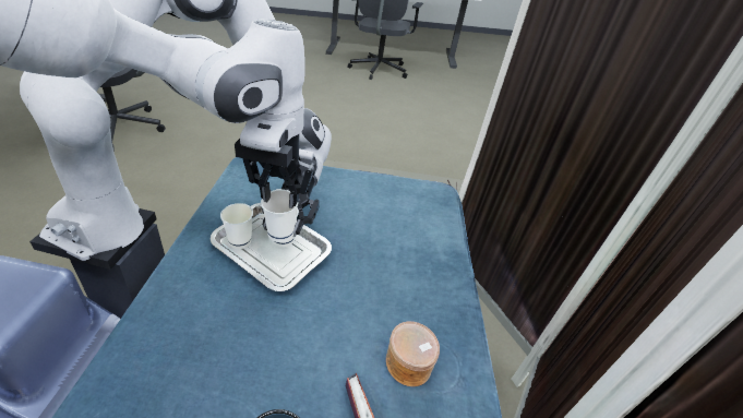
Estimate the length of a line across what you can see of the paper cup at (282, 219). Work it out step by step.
Physical size ≈ 10.8 cm
Edge pixels: (275, 190), (287, 240)
Size in the image = √((287 − 275)² + (240 − 190)²) = 51 px
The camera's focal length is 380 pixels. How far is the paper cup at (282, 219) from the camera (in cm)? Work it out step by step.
Distance = focal length × physical size ÷ size in the image = 380 × 10.8 ÷ 51 = 80.5 cm
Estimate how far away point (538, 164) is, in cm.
115.8
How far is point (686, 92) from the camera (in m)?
0.79
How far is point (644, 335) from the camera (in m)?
0.54
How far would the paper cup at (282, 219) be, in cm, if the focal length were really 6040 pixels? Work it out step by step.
Distance = focal length × physical size ÷ size in the image = 6040 × 10.8 ÷ 51 = 1279.1 cm
